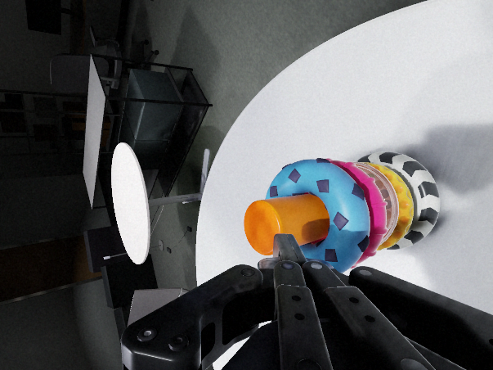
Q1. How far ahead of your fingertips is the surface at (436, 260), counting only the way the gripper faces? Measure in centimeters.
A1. 10.4 cm

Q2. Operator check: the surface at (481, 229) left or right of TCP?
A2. right

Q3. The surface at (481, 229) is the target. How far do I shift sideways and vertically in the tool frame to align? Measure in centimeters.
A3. right: 19.3 cm and down: 2.1 cm

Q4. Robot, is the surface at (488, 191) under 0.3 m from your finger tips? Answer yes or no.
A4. yes

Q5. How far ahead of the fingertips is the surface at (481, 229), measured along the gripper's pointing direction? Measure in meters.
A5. 0.082 m

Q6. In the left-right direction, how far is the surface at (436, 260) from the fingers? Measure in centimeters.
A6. right: 17.6 cm

